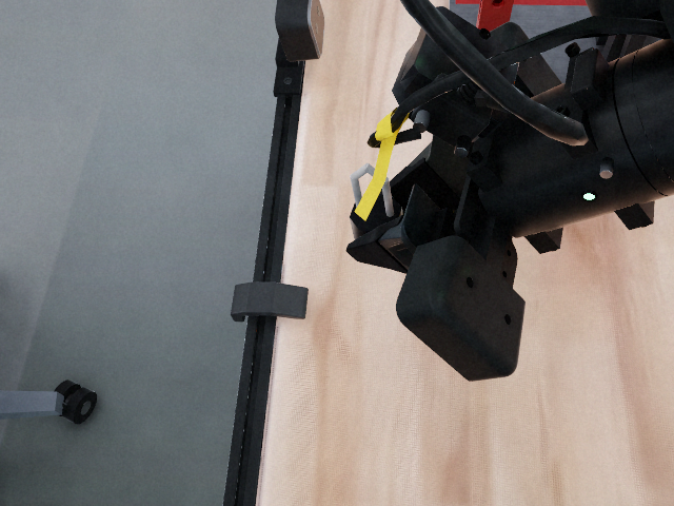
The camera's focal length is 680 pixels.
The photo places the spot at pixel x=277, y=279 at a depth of 48.1 cm.
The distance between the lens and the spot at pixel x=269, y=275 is 48.9 cm.
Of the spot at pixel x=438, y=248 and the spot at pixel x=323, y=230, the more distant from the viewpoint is the spot at pixel x=323, y=230.
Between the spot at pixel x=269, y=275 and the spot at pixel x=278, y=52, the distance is 19.6 cm.
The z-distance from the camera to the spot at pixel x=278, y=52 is 56.2 cm.
